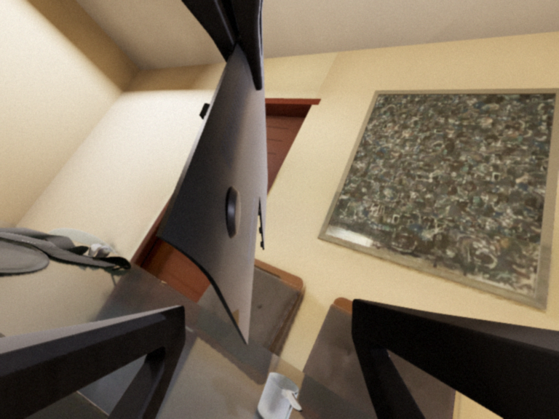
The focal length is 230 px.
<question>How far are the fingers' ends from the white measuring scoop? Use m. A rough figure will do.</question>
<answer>0.33 m.</answer>
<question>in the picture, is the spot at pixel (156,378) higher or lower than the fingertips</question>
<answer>Lower.</answer>
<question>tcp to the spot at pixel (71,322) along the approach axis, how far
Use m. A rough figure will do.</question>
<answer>0.24 m.</answer>
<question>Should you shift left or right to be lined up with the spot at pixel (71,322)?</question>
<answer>Left.</answer>
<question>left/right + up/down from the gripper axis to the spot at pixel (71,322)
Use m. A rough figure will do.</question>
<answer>Left 0.30 m, down 0.15 m.</answer>
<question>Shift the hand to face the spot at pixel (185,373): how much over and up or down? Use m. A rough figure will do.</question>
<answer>Left 0.14 m, down 0.22 m.</answer>
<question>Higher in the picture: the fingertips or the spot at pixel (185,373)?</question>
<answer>The fingertips.</answer>
